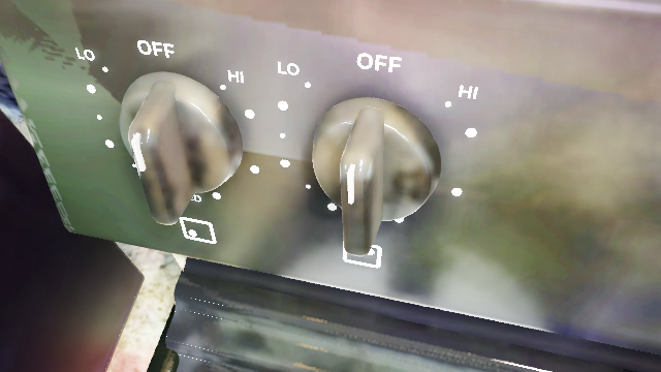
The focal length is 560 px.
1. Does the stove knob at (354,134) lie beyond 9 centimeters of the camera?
yes
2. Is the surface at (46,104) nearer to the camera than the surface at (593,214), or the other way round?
the surface at (593,214)
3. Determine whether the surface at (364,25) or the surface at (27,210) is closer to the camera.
the surface at (364,25)
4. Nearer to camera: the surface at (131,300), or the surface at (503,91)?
the surface at (503,91)
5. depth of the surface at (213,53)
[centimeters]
18.1 centimeters
